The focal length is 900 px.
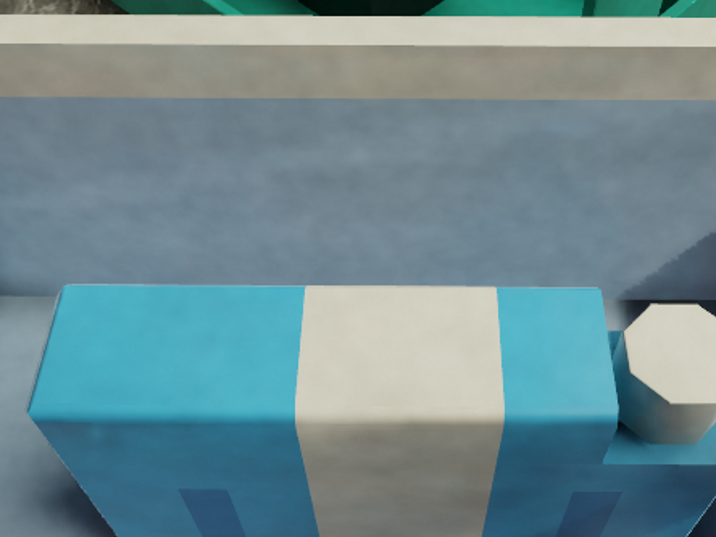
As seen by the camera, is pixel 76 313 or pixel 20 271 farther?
pixel 20 271

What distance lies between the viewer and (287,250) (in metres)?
0.148

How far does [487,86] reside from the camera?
11.8 cm

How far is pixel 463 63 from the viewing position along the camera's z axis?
11.5cm

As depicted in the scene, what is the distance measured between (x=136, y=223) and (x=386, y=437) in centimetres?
6.6

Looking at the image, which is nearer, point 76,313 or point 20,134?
point 76,313

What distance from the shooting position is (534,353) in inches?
3.82

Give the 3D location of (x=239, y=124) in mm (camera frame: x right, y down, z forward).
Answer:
(-16, -20, 125)

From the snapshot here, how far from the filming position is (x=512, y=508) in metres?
0.112

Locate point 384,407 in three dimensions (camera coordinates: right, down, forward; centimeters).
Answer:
(0.3, 1.5, 9.4)

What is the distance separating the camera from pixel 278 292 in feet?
0.339

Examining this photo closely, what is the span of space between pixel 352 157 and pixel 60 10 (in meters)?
0.170

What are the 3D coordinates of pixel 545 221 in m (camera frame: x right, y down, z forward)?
(0.030, -0.007, 0.140)

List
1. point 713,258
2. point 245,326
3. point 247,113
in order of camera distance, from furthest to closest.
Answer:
point 713,258, point 247,113, point 245,326

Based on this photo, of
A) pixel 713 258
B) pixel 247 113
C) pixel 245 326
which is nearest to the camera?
pixel 245 326

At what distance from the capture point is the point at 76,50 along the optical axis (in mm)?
116

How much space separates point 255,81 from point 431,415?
0.052m

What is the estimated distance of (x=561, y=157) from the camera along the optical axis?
12.8 centimetres

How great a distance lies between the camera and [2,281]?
158mm

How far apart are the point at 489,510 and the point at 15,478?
75 millimetres

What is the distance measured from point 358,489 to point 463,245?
5.1cm

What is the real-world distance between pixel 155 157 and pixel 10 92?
0.81 inches
